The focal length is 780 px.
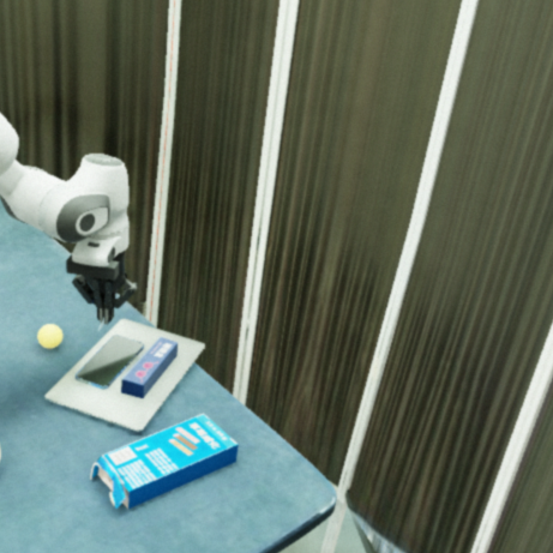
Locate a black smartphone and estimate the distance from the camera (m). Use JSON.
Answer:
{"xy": [101, 373], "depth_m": 1.565}

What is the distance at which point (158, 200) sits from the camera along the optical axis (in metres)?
2.557

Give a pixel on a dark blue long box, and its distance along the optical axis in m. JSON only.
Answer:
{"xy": [161, 350], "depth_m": 1.604}

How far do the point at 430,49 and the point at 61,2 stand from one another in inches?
42.47

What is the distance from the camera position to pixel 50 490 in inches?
52.38

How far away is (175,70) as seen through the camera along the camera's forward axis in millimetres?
2319

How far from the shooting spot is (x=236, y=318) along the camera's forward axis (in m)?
2.312

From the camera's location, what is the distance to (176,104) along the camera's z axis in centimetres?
237.2

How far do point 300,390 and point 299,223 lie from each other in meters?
0.469

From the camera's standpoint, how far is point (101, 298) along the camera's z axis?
1.506 meters

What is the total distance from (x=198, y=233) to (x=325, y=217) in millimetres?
646

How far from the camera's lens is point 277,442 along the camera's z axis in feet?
4.902

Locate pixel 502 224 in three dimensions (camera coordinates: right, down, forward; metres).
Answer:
(0.383, -0.088, 1.317)

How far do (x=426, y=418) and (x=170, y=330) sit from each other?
1307mm

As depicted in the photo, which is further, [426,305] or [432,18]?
[426,305]

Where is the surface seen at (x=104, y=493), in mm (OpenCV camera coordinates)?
(-293, 370, 1338)

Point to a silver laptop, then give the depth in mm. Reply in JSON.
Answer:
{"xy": [124, 409], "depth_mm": 1496}

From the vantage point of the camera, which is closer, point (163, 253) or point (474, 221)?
point (474, 221)

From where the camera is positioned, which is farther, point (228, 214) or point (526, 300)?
point (228, 214)

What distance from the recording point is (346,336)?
191.2cm

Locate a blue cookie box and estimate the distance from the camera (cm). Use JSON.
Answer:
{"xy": [136, 480], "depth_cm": 131.5}
